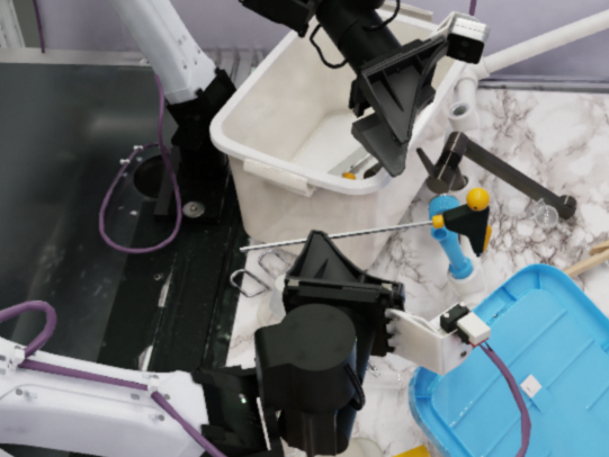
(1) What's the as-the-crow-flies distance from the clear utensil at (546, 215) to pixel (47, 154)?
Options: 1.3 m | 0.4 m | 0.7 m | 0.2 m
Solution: 0.7 m
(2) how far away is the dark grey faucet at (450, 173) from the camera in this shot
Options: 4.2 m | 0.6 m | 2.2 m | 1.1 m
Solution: 1.1 m
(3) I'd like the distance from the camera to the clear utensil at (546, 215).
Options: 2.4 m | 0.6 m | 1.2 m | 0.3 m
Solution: 1.2 m
